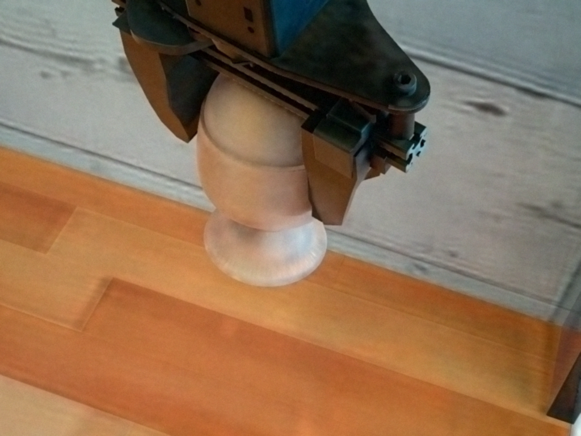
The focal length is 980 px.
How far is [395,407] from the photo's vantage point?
394mm

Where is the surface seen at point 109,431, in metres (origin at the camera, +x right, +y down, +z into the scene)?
(-0.069, 0.082, 0.376)

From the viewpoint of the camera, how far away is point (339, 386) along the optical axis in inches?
15.65

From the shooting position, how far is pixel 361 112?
0.246 meters

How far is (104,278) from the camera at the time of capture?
1.382 feet

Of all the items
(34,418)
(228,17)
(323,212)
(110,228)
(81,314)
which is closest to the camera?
(228,17)

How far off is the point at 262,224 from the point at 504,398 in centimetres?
15.7

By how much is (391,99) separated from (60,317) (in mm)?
221

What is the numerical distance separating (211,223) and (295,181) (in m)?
0.060

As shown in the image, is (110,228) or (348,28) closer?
(348,28)

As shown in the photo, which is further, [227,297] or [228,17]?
[227,297]

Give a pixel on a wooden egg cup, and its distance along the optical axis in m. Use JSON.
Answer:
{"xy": [249, 201], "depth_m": 0.290}

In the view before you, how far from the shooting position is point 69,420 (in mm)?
378

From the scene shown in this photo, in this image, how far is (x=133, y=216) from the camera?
1.458ft

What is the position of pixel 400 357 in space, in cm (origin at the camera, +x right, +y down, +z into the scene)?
(4.6, 5.8, 40.9)

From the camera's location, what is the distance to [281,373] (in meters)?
0.399

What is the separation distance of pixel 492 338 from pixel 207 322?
12.1 cm

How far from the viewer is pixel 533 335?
1.383 ft
